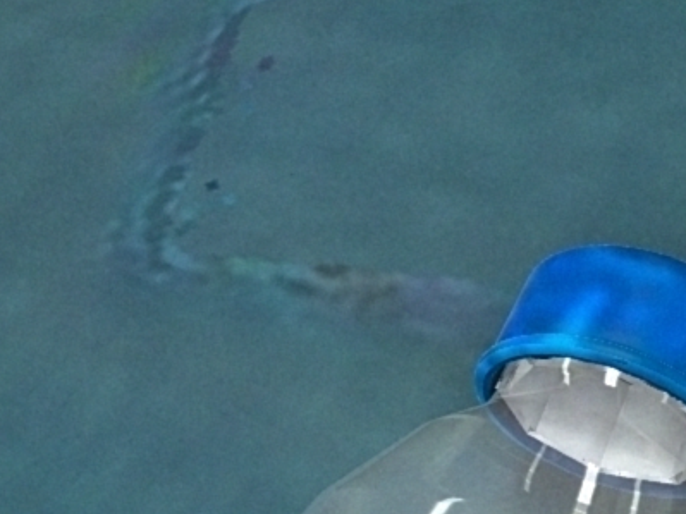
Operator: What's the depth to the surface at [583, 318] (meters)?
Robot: about 0.136 m
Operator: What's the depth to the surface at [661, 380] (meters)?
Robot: about 0.130 m
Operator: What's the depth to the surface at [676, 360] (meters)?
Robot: about 0.132 m
